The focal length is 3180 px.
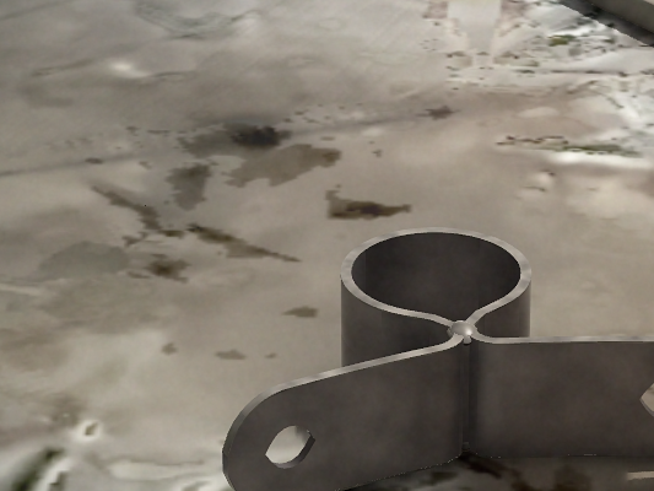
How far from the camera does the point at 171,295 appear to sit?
2.163 ft

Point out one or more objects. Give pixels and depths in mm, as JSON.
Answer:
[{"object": "grey steel ring clamp", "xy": [407, 372], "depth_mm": 585}]

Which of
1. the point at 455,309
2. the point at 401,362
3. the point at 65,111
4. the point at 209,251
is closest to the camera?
the point at 401,362

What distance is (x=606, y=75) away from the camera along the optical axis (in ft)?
2.473

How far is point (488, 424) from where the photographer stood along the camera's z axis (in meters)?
0.597

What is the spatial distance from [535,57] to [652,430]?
0.185 metres

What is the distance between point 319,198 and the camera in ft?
2.290

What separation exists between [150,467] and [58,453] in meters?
0.018

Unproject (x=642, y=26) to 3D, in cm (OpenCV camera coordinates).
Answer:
(7.7, -5.3, 77.5)

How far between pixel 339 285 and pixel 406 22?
13.6 cm

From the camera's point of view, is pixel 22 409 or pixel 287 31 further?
pixel 287 31

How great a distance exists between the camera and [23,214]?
692 mm

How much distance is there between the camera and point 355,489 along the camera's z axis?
59.2 cm

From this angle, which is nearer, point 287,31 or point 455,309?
point 455,309

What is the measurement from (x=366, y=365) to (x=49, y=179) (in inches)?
5.81

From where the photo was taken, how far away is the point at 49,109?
2.425 feet

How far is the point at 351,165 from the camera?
71.2 centimetres

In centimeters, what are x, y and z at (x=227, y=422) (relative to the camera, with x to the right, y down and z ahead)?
(-1.9, 3.4, 61.4)
